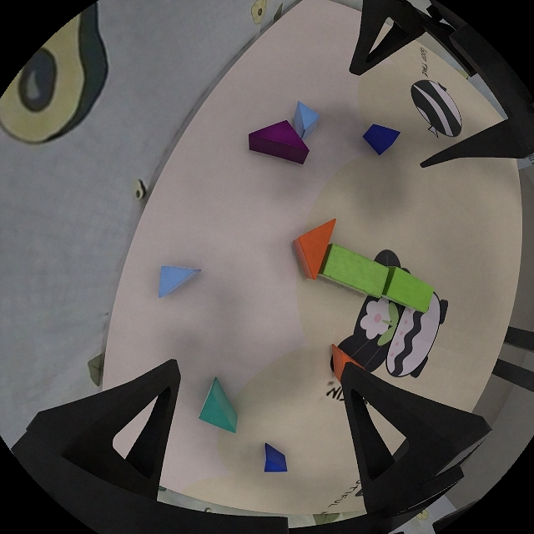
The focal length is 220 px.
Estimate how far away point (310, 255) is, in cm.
16.9
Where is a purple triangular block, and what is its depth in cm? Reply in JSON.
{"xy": [291, 147], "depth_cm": 16.9}
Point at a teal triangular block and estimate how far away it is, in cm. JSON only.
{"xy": [215, 413], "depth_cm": 16.5}
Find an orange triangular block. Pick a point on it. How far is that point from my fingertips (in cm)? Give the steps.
Where the fingertips would meet: pixel (261, 374), depth: about 10.1 cm
Orange triangular block: pixel (318, 238), depth: about 16.9 cm
Forward = object depth - fingertip depth = 16.9 - 10.1 = 6.8 cm
Right of the fingertips: about 4.4 cm
Down from the fingertips: about -7.7 cm
Straight-line distance = sqrt(forward^2 + right^2 + down^2) = sqrt(6.8^2 + 4.4^2 + (-7.7)^2) = 11.2 cm
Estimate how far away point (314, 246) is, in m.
0.169
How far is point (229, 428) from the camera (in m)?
0.165
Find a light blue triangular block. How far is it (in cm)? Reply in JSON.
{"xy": [171, 274], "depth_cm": 16.3}
